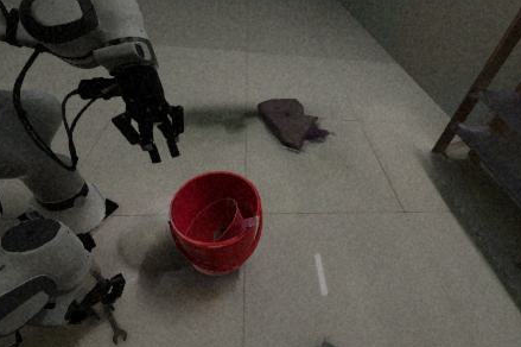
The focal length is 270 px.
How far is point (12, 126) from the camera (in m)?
0.56
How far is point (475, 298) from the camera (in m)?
0.83
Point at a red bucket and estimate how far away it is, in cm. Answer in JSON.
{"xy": [243, 190], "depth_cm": 80.5}
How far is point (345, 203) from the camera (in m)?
1.04
